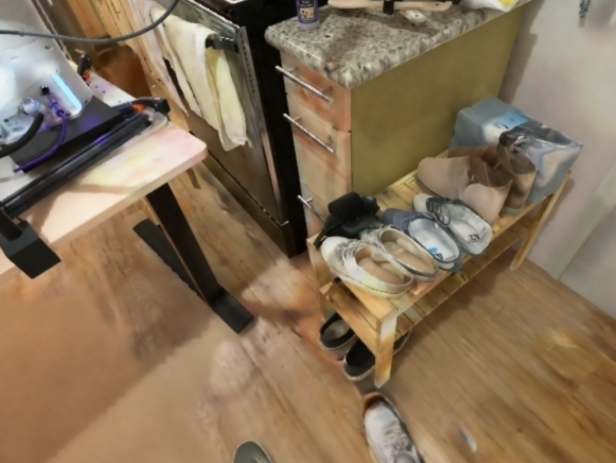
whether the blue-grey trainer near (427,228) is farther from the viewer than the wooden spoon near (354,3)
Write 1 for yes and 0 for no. 1
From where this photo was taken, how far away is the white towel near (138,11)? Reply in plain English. The image puts the white towel near (138,11) at a depth of 1.094 m.
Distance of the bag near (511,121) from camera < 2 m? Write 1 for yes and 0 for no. 1
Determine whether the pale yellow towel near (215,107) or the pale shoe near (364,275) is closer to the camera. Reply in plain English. Between the pale yellow towel near (215,107) and the pale shoe near (364,275), the lens is nearest to the pale shoe.
